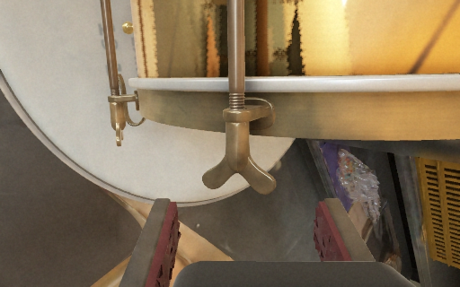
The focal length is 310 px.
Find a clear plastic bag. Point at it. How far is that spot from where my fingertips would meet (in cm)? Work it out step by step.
Where the fingertips would meet: pixel (246, 219), depth ~ 11.2 cm
Clear plastic bag: pixel (347, 169), depth ~ 120.9 cm
Ahead = object depth - fingertip depth = 120.9 - 11.2 = 109.7 cm
Right of the fingertips ~ 45.3 cm
Down from the fingertips ~ 7.6 cm
Total distance = sqrt(ahead**2 + right**2 + down**2) = sqrt(109.7**2 + 45.3**2 + 7.6**2) = 118.9 cm
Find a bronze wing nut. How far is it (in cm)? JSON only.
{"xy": [246, 165], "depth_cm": 12.8}
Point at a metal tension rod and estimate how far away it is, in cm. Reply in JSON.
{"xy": [114, 83], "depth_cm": 22.0}
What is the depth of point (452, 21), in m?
0.12
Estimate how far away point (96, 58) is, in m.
0.30
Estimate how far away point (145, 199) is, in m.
0.36
